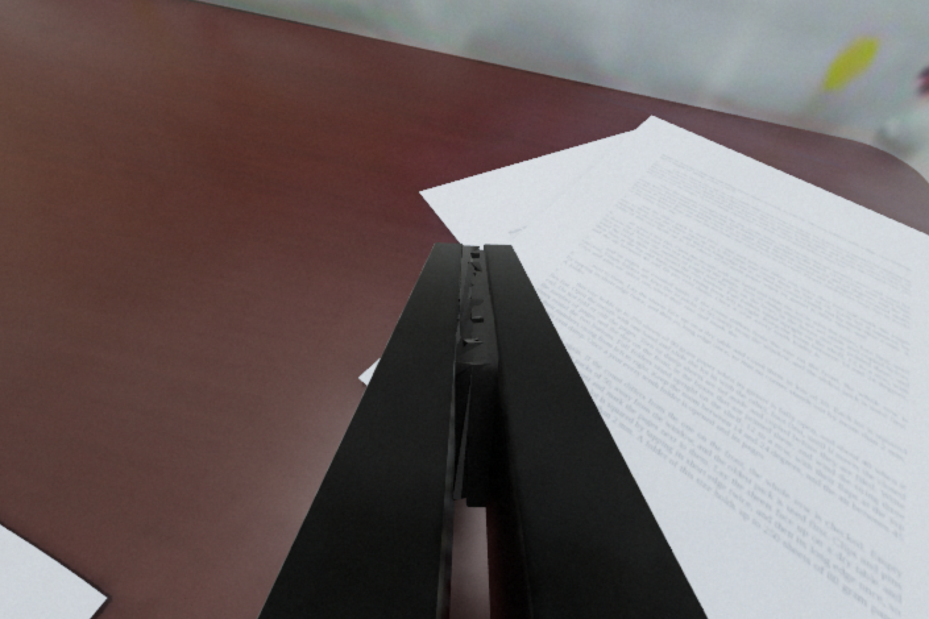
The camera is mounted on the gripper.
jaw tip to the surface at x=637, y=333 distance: 10 cm.
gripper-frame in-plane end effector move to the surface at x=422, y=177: Left: 3 cm / up: 2 cm.
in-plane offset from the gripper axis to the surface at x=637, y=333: Right: 7 cm / down: 4 cm.
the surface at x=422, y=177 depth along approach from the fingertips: 14 cm.
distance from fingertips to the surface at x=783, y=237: 22 cm.
